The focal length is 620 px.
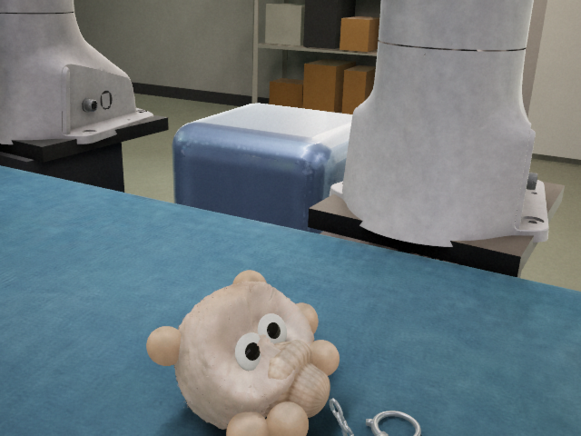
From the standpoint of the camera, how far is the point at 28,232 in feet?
1.587

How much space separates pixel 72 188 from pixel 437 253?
0.344 meters

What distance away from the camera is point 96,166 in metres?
0.760

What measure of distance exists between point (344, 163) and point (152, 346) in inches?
18.44

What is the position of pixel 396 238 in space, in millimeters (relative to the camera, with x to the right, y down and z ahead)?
(80, 15, 467)

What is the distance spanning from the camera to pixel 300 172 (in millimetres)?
664

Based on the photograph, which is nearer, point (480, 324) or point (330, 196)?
point (480, 324)

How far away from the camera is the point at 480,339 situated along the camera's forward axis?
1.171ft

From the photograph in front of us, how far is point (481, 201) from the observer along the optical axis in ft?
1.495

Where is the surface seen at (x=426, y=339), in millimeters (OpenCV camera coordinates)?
(78, 70, 355)

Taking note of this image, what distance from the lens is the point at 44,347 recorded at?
13.18 inches

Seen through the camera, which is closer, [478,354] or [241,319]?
[241,319]

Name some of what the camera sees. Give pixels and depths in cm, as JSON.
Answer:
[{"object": "teddy bear keychain", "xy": [237, 376], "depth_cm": 25.9}]

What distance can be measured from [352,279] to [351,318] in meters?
0.054

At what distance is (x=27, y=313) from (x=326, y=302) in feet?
0.593

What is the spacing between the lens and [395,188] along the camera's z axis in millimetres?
466

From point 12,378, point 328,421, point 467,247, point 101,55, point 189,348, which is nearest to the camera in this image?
point 189,348

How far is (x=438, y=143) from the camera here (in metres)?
0.445
